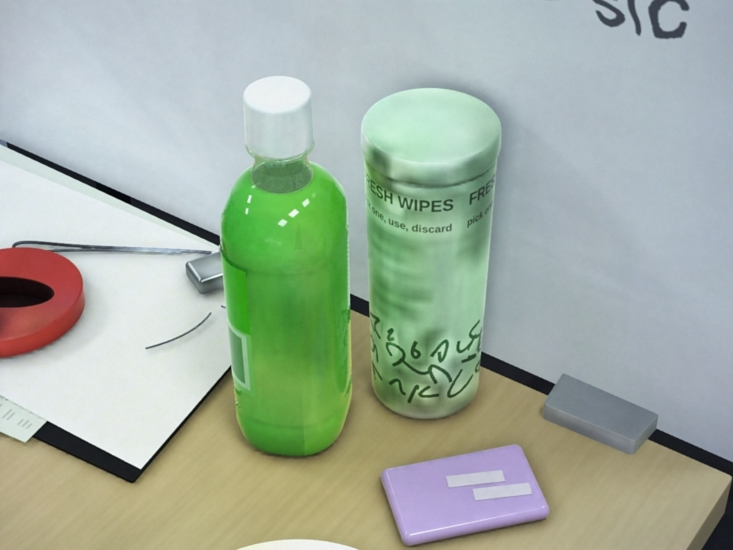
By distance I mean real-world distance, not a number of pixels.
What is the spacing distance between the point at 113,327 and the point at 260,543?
0.235 meters

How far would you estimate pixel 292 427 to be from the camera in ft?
2.418

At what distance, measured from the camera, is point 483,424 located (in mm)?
773

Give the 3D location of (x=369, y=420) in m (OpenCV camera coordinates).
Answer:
(0.001, 0.081, 0.777)

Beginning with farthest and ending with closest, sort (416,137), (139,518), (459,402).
(459,402) → (139,518) → (416,137)

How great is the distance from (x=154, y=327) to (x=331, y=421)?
5.80 inches

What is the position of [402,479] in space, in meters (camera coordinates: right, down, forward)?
(0.019, 0.106, 0.729)

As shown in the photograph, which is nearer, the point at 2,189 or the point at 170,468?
the point at 170,468

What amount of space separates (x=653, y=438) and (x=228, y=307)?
4.064ft

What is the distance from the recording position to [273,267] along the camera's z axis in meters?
0.669

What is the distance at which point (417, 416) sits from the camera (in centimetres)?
77.3

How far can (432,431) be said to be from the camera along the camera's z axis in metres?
0.769

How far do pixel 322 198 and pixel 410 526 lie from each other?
6.77 inches

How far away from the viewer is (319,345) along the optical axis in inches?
27.71

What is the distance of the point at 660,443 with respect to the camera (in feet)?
6.015

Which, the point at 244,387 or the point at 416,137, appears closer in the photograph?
the point at 416,137

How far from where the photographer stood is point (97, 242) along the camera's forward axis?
2.938 feet

